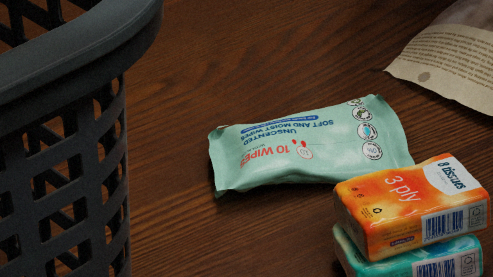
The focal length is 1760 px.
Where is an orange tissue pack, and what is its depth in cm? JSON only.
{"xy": [375, 214], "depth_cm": 93.0}
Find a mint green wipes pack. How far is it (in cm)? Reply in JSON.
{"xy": [267, 147], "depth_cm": 104.0}
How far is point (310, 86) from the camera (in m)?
1.14
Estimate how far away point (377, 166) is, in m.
1.04
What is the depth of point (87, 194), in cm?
72.3
